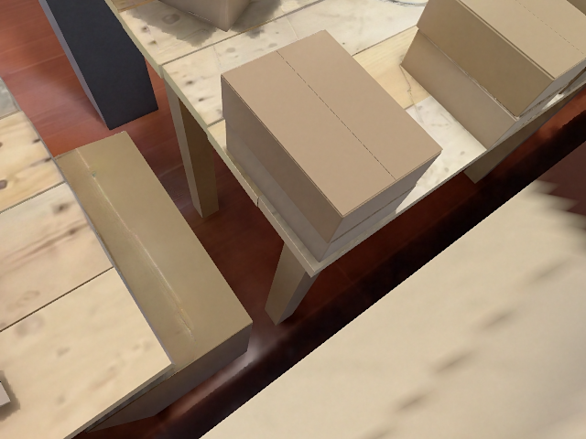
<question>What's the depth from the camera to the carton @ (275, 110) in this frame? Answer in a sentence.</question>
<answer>The depth is 28.3 cm.</answer>
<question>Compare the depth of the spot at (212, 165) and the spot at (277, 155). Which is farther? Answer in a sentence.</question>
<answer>The more distant is the spot at (212, 165).</answer>
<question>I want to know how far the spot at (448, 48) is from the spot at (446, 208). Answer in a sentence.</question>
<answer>That's roughly 70.1 cm.</answer>
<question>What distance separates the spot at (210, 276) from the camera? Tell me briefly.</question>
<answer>Roughly 51.4 cm.</answer>
